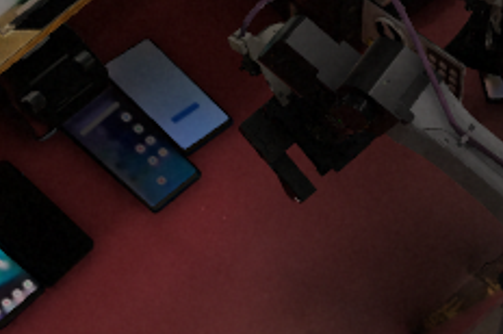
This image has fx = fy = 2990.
1. real length of the blue screen phone at (150,181) in centimetres? A rough figure will do.
I make the blue screen phone at (150,181) about 16 centimeters.
